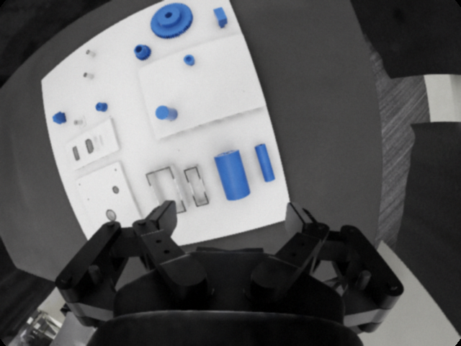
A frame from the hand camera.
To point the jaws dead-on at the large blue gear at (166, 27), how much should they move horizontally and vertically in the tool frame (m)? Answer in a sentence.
You point straight at the large blue gear at (166, 27) after moving 0.091 m to the left and 0.213 m up.

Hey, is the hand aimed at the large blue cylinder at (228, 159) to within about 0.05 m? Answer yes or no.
yes

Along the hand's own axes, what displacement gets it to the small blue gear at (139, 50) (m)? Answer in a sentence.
Relative to the gripper's fingertips, the small blue gear at (139, 50) is positioned 0.131 m to the left, 0.182 m up and 0.109 m forward.

